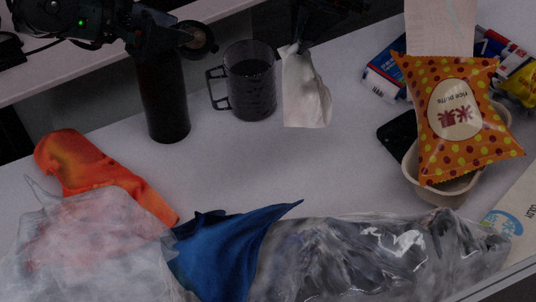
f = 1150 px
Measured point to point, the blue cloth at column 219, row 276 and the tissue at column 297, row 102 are 0.8 ft apart.
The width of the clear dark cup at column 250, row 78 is 0.3 ft.
